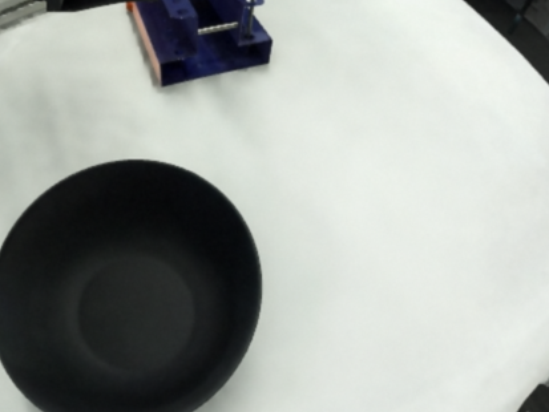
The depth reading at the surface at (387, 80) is 440 millimeters.
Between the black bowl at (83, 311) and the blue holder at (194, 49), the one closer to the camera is the black bowl.
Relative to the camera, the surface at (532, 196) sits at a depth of 383 millimeters.
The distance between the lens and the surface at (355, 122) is 395 millimeters.
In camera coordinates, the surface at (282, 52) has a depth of 439 millimeters.
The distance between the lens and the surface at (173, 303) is 273 millimeters.
